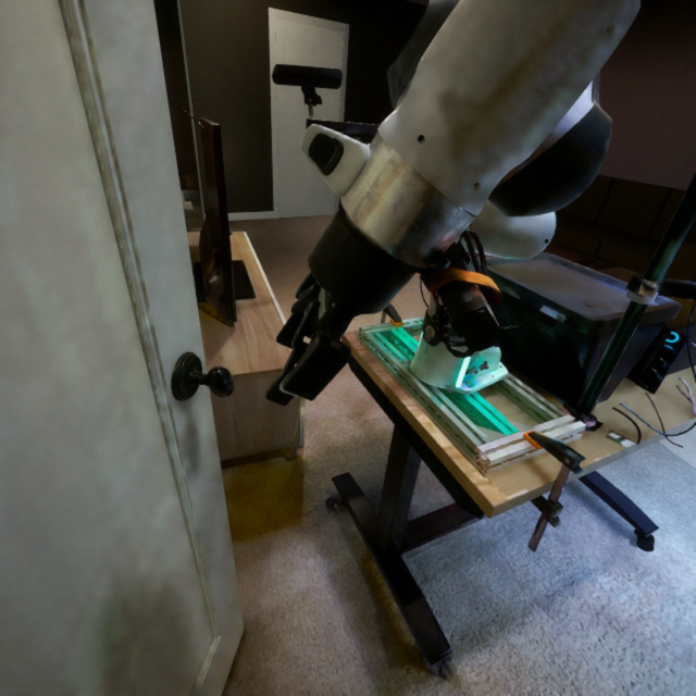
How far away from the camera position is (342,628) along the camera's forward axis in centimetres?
106.5

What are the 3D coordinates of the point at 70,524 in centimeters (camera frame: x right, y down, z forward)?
(-27.5, 17.5, 37.7)

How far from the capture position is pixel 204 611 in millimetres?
769

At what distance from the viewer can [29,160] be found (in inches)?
11.21

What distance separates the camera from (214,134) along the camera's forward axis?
1.180 metres

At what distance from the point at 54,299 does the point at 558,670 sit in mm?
1400

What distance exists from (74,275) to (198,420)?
1.003 ft

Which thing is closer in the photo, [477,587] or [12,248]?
[12,248]

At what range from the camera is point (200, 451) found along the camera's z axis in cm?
61.2

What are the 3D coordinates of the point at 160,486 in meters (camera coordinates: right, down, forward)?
(-0.262, 0.194, 0.533)

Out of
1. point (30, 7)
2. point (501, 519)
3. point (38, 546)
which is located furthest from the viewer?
point (501, 519)

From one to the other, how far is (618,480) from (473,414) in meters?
1.277

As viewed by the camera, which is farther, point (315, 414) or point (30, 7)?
point (315, 414)

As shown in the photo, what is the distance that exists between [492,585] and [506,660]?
0.641 feet

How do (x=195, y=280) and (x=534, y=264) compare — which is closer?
(x=534, y=264)

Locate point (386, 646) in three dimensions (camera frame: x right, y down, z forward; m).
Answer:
(0.105, 0.812, 1.036)

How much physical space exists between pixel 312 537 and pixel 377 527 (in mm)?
277

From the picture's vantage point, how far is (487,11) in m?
0.185

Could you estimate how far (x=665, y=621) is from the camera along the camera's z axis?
3.751 ft

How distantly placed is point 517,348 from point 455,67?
32.38 inches

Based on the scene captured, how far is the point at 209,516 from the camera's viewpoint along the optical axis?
2.249 ft

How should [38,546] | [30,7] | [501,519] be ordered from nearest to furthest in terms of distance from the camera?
1. [30,7]
2. [38,546]
3. [501,519]

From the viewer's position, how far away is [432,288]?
0.281 m
